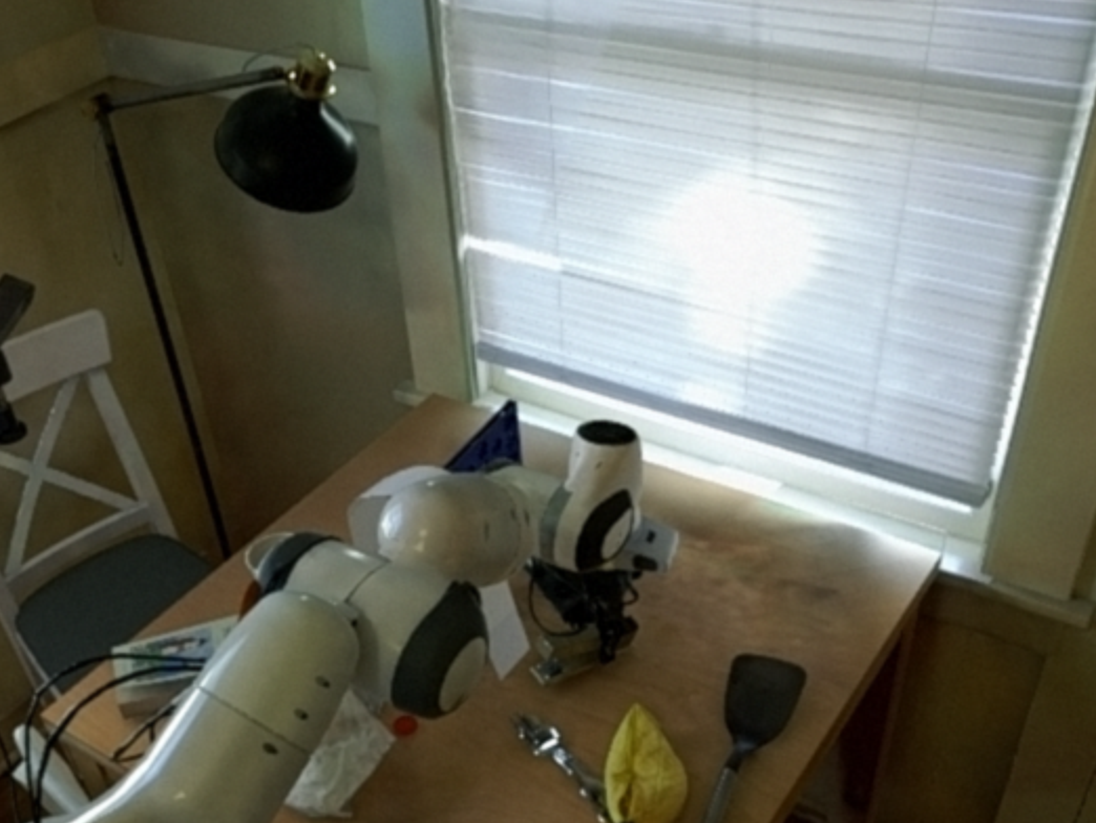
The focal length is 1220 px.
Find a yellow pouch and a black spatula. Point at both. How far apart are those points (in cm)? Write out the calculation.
Yellow pouch: at (637, 775), depth ≈ 139.7 cm
Black spatula: at (756, 716), depth ≈ 149.6 cm
Offset in the image plane ≈ 17.2 cm
Depth offset = 149.6 - 139.7 = 9.9 cm
Total distance = √(offset in the image plane² + depth offset²) = √(17.2² + 9.9²) = 19.8 cm
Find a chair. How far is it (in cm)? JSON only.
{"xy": [154, 565], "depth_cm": 226.6}
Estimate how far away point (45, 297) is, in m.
2.295
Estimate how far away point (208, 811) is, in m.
0.895
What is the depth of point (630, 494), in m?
1.391
